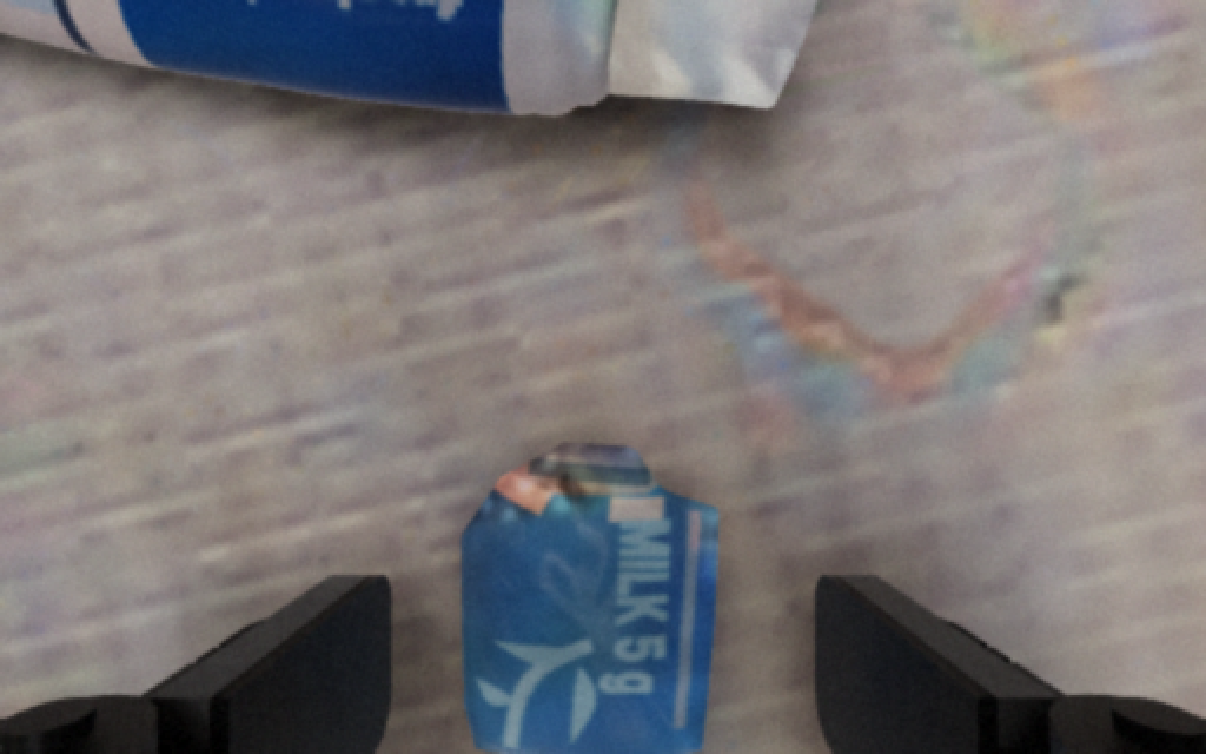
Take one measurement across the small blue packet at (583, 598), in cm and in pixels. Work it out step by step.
True span ≈ 4.0 cm
Endpoints: (461, 598), (715, 598)
Span in pixels = 715 - 461 = 254 px
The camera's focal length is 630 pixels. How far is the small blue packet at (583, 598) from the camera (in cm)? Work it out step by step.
Depth = focal length * true span / span in pixels = 630 * 4.0 / 254 = 9.9 cm
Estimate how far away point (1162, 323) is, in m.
0.100
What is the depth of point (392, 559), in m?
0.101
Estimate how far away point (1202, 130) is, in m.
0.101
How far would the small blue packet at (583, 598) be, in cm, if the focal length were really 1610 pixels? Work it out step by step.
Depth = focal length * true span / span in pixels = 1610 * 4.0 / 254 = 25.4 cm
